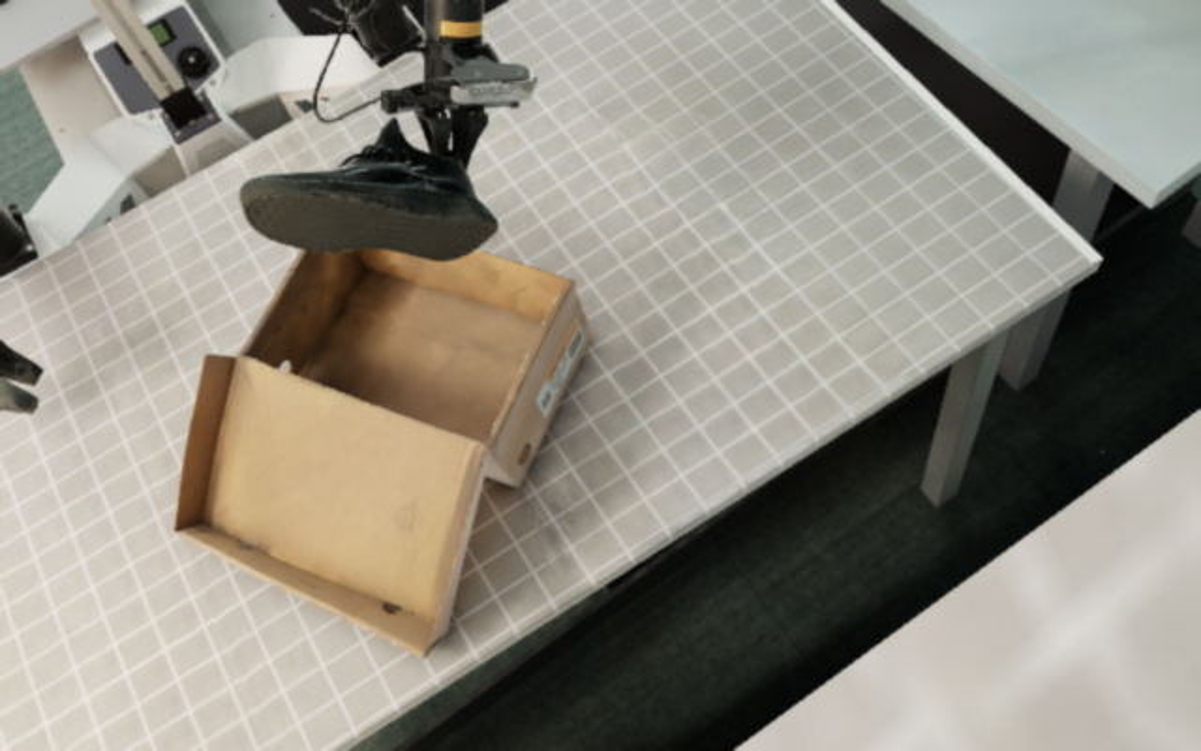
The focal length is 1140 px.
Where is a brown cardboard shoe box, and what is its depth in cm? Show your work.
Pixel: (327, 513)
Edges: (244, 344), (521, 481)
Size in the image = √((521 − 244)² + (481 − 344)²) = 309 px
Real size ≈ 34.2 cm
Distance from the camera = focal length × real size ÷ size in the image = 1140 × 34.2 ÷ 309 = 126.2 cm
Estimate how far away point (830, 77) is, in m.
1.465
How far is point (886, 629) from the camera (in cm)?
186.7
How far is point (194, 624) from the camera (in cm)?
124.2
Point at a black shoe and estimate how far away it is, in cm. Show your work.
Pixel: (395, 183)
Edges: (291, 246), (465, 170)
Size in the image = √((465 − 291)² + (246 − 170)²) = 190 px
Real size ≈ 19.3 cm
Distance from the camera = focal length × real size ÷ size in the image = 1140 × 19.3 ÷ 190 = 115.8 cm
